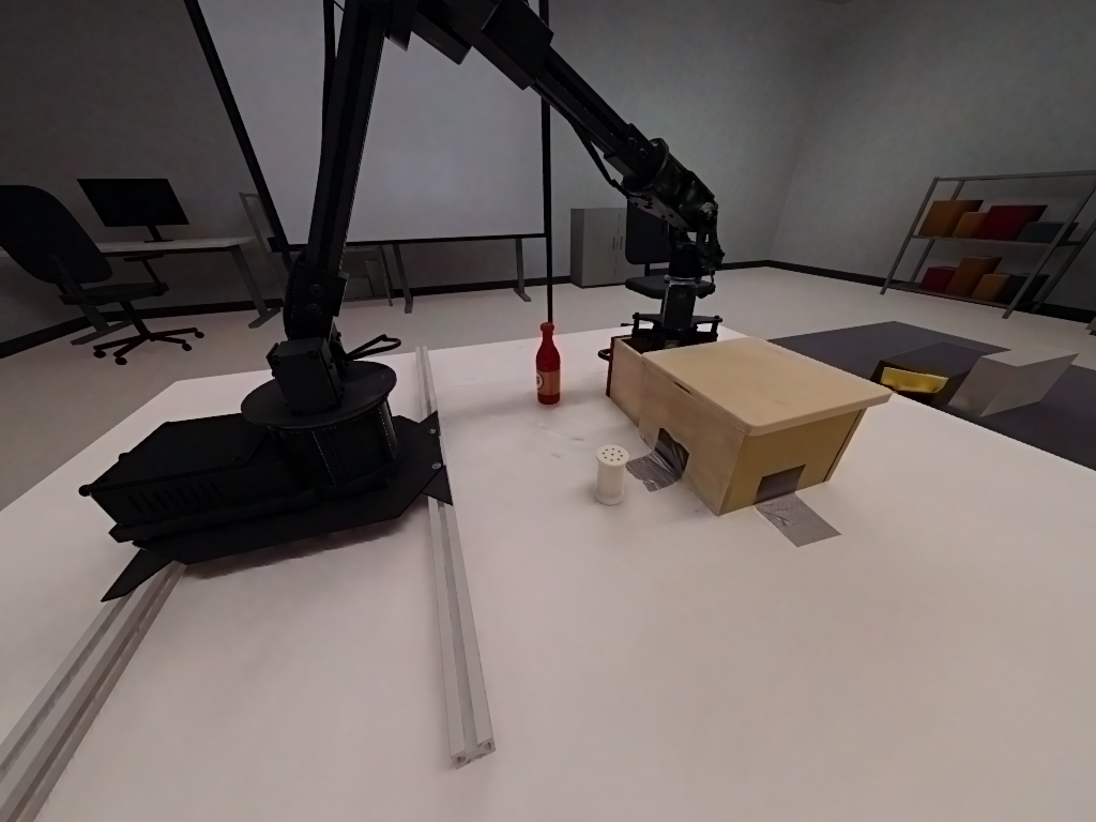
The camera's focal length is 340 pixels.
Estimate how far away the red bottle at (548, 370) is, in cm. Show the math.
Physical size ~ 11.1 cm
Edge pixels: (548, 322), (548, 404)
Size in pixels = 404 - 322 = 82 px
Distance = focal length * physical size / size in pixels = 340 * 11.1 / 82 = 46.0 cm
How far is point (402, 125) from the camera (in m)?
1.50
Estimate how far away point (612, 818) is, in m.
0.16
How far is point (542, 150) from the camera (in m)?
1.69
